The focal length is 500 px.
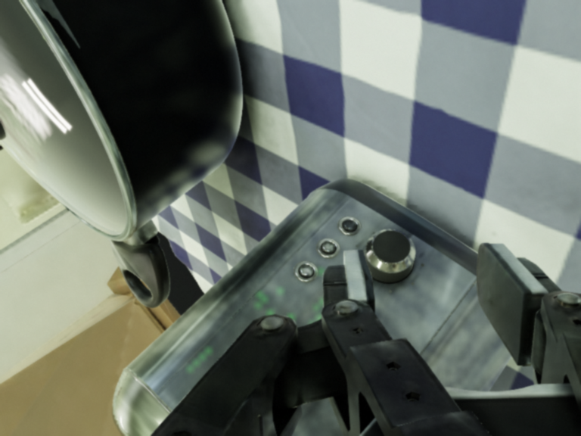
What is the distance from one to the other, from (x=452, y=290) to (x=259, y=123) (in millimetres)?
175

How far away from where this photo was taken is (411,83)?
239 millimetres

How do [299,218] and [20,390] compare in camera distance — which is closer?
[299,218]

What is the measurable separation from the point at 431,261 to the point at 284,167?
14.0 centimetres

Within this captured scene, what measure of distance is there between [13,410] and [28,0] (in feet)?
2.636

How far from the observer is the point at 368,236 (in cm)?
26.7

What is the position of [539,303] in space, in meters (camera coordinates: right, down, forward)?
(0.063, 0.022, 0.128)

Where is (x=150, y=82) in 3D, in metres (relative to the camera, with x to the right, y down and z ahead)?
(-0.071, -0.069, 0.256)

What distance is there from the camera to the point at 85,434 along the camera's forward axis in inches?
33.77

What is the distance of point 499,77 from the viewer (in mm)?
207

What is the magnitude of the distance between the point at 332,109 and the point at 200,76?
76 millimetres

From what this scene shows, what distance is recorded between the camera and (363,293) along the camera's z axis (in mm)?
134

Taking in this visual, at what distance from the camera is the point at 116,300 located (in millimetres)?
1045

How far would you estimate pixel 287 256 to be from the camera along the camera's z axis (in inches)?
10.44

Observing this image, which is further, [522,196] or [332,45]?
[332,45]

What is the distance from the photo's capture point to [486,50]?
204 millimetres

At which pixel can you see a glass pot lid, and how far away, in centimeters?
(83, 175), 28.2 centimeters

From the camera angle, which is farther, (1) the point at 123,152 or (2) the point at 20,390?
(2) the point at 20,390
